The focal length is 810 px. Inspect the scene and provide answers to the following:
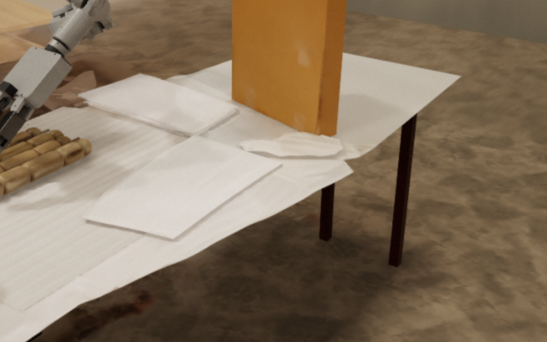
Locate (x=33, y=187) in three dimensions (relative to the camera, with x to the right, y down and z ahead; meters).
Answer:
(-0.555, 0.039, 1.871)

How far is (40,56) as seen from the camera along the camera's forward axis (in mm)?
1851

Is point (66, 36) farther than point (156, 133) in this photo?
No

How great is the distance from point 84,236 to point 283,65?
780 mm

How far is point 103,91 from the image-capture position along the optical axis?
2.431m

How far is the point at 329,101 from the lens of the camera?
211.8 cm

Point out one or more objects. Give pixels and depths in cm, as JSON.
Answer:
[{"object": "orange-brown panel", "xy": [295, 36], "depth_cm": 210.8}, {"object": "crumpled white sheet", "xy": [314, 141], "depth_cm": 208.8}, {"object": "white foam sheet", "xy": [163, 206], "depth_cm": 177.8}]

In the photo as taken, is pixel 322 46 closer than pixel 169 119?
Yes

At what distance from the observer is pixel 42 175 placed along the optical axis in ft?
6.232

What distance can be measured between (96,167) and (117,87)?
54.1 cm

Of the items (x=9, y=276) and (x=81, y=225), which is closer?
(x=9, y=276)

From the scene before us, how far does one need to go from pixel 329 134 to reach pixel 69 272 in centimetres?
87.3

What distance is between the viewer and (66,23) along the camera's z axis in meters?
1.863

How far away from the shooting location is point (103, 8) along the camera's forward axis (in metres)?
2.059

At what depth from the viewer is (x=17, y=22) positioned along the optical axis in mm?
3178

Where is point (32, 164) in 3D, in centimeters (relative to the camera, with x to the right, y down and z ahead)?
(-55.8, -1.5, 187.8)

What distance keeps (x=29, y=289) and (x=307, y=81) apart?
0.941 meters

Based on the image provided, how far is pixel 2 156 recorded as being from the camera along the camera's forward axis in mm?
1919
